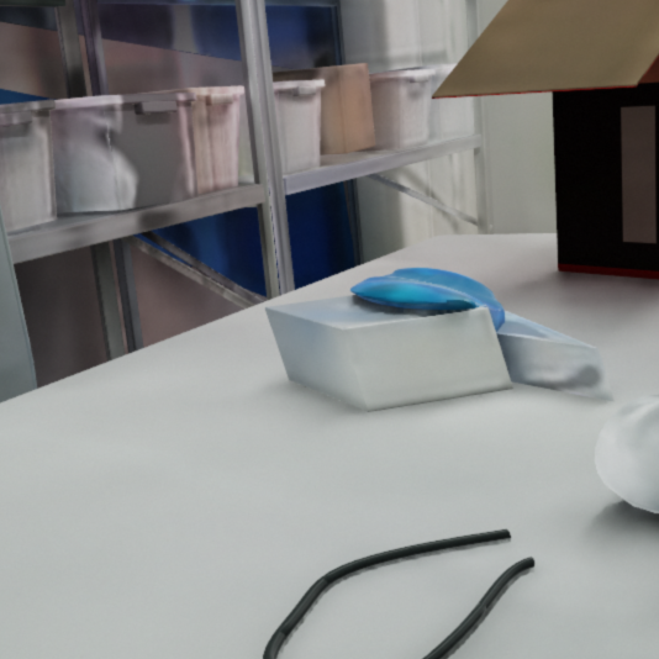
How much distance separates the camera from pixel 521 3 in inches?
36.55

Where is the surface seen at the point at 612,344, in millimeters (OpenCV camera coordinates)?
(188, 11, 730)

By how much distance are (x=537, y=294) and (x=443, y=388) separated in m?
0.309

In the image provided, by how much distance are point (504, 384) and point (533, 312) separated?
216mm

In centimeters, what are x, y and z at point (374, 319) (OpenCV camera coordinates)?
(2.6, -0.6, 64.3)

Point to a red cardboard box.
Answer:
(653, 130)

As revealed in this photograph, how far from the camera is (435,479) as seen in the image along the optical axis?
1.679 ft

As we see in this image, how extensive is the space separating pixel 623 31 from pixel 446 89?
5.92 inches

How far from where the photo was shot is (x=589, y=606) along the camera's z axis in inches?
14.77

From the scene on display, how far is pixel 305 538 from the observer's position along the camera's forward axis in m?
0.456

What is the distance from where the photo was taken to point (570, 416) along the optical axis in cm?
58.7

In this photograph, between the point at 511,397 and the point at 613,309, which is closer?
the point at 511,397

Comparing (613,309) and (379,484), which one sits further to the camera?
(613,309)

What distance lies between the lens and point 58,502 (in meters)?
0.527

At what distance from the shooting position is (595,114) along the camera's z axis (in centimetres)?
95.0

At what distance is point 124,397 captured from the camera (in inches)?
28.02

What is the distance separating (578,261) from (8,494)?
1.997ft
